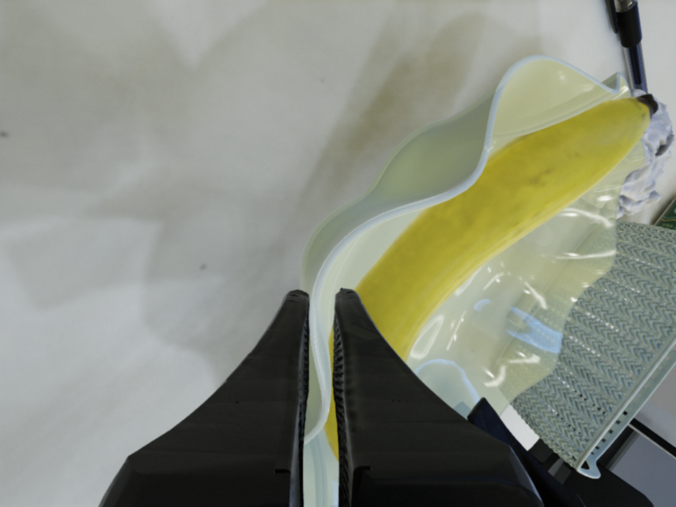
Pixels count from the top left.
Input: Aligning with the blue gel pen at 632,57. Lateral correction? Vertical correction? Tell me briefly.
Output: 0.181 meters right and 0.057 meters up, roughly.
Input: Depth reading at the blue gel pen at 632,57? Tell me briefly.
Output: Close to 0.249 meters.
